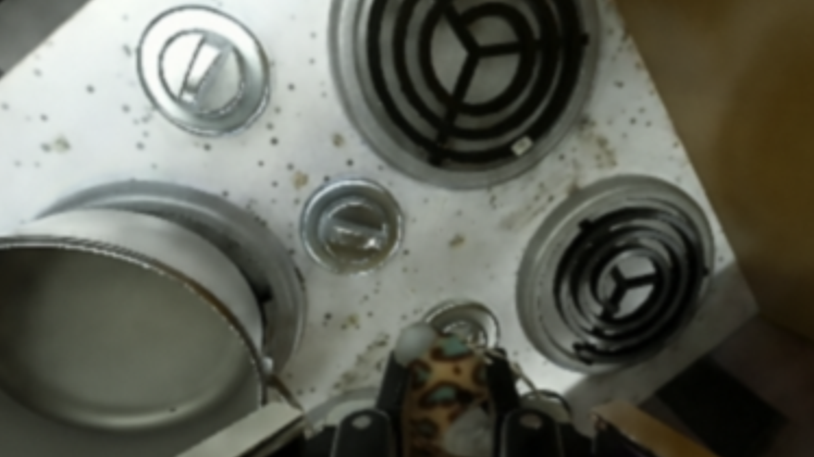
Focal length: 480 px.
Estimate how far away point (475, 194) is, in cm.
26.5
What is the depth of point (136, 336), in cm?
22.8
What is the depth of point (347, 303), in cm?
27.0
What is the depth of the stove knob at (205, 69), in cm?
20.5
